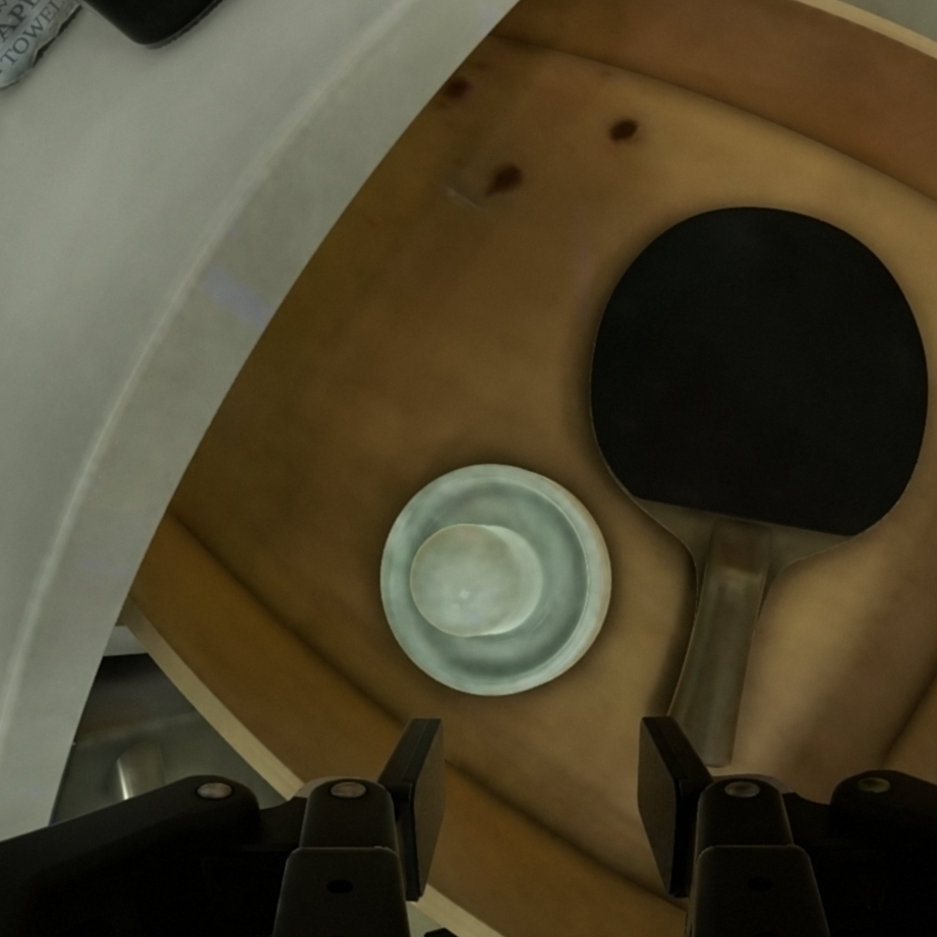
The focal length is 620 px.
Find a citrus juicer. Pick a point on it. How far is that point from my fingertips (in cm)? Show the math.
Where the fingertips would meet: at (542, 762), depth ≈ 11.9 cm
Citrus juicer: at (474, 607), depth ≈ 21.3 cm
Ahead = object depth - fingertip depth = 21.3 - 11.9 = 9.4 cm
Right of the fingertips ≈ -2.3 cm
Down from the fingertips ≈ -1.1 cm
Straight-line distance = √(ahead² + right² + down²) = √(9.4² + (-2.3)² + (-1.1)²) = 9.7 cm
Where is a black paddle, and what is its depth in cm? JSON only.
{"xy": [795, 363], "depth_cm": 24.9}
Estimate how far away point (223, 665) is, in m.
0.225
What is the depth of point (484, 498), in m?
0.275
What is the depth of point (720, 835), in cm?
6.2
